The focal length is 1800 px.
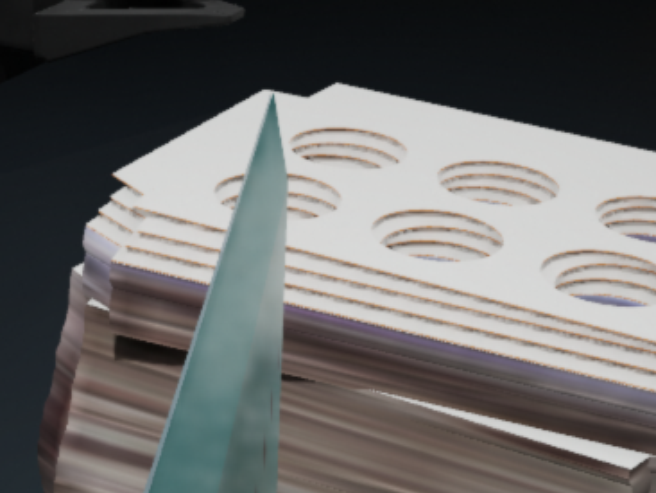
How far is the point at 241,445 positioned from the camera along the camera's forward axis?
0.24 m

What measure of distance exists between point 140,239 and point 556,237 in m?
0.14

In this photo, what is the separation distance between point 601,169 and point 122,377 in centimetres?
19.7

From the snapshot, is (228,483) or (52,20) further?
(52,20)

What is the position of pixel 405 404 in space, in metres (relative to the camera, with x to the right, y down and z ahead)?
(0.023, 0.047, 0.536)

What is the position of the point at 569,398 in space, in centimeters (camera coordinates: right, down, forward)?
(6.9, 4.4, 52.1)

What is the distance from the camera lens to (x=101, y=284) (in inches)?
22.91

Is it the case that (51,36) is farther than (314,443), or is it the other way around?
(51,36)

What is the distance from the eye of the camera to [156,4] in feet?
2.40

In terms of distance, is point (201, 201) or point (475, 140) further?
point (475, 140)

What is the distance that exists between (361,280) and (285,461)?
0.06 m

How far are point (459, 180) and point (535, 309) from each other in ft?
0.38

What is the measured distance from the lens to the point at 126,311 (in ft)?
1.85

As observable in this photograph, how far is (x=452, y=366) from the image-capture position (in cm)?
53.2

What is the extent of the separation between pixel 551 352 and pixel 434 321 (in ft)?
0.12

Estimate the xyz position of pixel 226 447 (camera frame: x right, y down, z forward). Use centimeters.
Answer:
(-1.3, 2.5, 22.3)

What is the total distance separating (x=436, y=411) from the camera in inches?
20.94

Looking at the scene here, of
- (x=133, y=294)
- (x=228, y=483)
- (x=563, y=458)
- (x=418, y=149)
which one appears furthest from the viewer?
(x=418, y=149)

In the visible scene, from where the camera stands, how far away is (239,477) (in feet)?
0.80

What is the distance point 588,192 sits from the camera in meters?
0.63

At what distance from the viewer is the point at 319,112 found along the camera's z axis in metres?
0.69

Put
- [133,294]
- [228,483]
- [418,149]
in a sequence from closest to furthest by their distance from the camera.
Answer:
[228,483] → [133,294] → [418,149]
